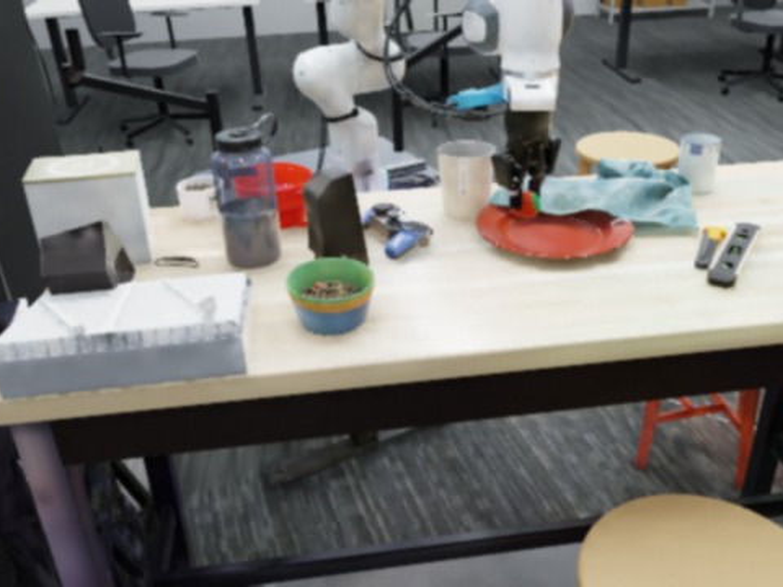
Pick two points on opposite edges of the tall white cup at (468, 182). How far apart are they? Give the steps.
Real size ≈ 8.9 cm
Opposite edges: (440, 182), (492, 182)
Size in pixels = 492 − 440 = 52 px
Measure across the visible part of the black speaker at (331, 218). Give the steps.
Real size ≈ 8.2 cm
Opposite edges: (306, 223), (360, 213)
Size in pixels = √((360 − 306)² + (223 − 213)²) = 55 px
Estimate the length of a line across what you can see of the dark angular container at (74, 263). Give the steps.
Real size ≈ 9.3 cm
Opposite edges: (76, 226), (93, 291)
Size in pixels = √((93 − 76)² + (291 − 226)²) = 67 px
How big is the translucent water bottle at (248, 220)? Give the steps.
Real size ≈ 18.2 cm
Opposite edges: (240, 153), (255, 268)
Size in pixels = √((255 − 240)² + (268 − 153)²) = 116 px
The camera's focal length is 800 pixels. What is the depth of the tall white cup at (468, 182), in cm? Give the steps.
Distance from the camera = focal length × real size / size in pixels = 800 × 8.9 / 52 = 136.9 cm
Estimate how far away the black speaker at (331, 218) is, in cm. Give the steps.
Distance from the camera = focal length × real size / size in pixels = 800 × 8.2 / 55 = 119.3 cm
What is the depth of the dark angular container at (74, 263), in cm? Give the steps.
Distance from the camera = focal length × real size / size in pixels = 800 × 9.3 / 67 = 111.0 cm
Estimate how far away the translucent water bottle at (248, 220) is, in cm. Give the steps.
Distance from the camera = focal length × real size / size in pixels = 800 × 18.2 / 116 = 125.5 cm
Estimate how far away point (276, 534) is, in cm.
208.5
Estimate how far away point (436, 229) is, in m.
1.37
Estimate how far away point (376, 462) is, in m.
2.31
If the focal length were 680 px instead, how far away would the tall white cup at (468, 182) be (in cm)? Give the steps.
Distance from the camera = focal length × real size / size in pixels = 680 × 8.9 / 52 = 116.4 cm
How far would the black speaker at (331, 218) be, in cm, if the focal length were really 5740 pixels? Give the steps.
Distance from the camera = focal length × real size / size in pixels = 5740 × 8.2 / 55 = 855.8 cm
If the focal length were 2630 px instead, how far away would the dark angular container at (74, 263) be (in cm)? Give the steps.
Distance from the camera = focal length × real size / size in pixels = 2630 × 9.3 / 67 = 365.1 cm
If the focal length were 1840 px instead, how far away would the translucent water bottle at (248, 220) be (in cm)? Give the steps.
Distance from the camera = focal length × real size / size in pixels = 1840 × 18.2 / 116 = 288.7 cm
